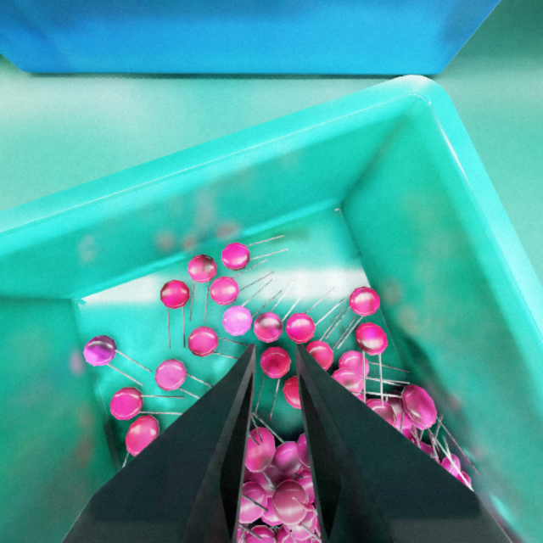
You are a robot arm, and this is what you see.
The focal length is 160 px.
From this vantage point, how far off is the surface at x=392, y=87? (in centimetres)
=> 6.0 centimetres
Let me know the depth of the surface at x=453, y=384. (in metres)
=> 0.084 metres
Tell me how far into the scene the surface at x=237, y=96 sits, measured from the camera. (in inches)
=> 5.1 inches
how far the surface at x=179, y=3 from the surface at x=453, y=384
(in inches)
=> 10.2 inches
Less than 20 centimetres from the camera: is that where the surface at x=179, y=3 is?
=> yes
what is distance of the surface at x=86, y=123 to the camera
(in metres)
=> 0.128 metres
